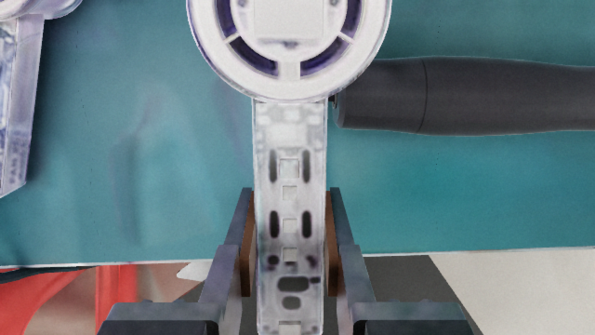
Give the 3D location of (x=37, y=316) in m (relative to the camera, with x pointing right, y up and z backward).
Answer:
(-0.569, -0.327, -1.064)

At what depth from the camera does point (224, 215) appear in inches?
11.46

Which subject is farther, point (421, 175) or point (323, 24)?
point (421, 175)

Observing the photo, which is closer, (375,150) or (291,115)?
(291,115)

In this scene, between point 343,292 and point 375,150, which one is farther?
point 375,150

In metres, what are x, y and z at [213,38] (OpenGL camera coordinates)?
(-0.024, 0.037, -0.140)

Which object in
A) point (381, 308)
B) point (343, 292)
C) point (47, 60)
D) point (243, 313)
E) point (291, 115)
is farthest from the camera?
point (243, 313)

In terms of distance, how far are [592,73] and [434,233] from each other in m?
0.12

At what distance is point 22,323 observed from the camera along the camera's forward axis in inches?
26.09

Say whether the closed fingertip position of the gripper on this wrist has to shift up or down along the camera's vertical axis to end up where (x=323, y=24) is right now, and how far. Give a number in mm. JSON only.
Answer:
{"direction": "up", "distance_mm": 56}

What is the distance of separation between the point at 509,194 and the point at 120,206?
233 millimetres

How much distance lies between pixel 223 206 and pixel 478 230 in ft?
0.51

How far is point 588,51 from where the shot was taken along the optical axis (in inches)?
10.88

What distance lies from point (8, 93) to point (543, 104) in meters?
0.27

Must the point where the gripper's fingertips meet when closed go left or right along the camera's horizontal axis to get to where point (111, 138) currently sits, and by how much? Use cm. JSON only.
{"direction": "left", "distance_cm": 10.6}

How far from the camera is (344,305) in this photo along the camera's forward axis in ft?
0.43

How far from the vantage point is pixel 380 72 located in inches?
9.44

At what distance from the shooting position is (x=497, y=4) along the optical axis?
27.2 centimetres

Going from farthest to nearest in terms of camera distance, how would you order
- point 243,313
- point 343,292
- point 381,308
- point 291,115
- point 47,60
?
point 243,313, point 47,60, point 291,115, point 343,292, point 381,308

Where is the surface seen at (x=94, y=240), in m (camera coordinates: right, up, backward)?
(-0.123, -0.044, -0.293)

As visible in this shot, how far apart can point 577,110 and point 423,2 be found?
0.324ft

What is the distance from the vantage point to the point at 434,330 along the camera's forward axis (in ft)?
0.35

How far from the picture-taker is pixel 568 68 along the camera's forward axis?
0.25m

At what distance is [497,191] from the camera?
29.0cm

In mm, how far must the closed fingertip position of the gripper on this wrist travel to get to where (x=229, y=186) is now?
101

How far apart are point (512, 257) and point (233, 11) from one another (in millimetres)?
1058

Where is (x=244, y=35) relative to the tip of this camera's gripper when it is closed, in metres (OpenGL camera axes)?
(-0.013, 0.054, 0.055)
